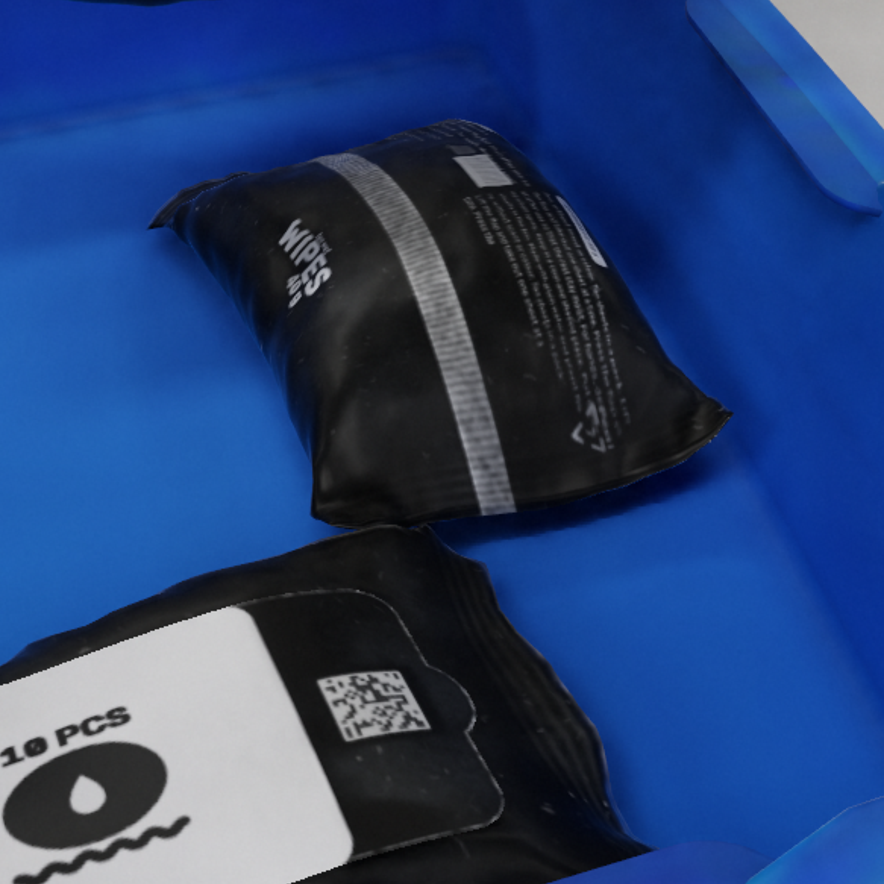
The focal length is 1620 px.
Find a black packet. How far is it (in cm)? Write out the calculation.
Location: (478, 285)
Endpoints: (286, 409), (592, 234)
Apparent size = sqrt((592 - 286)^2 + (409 - 234)^2) = 353 px
Physical size ≈ 7.0 cm
Distance from the camera = focal length * physical size / apparent size = 1620 * 7.0 / 353 = 32.1 cm
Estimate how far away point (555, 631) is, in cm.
29.3
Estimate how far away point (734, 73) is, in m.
0.30
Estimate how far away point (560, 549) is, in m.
0.31
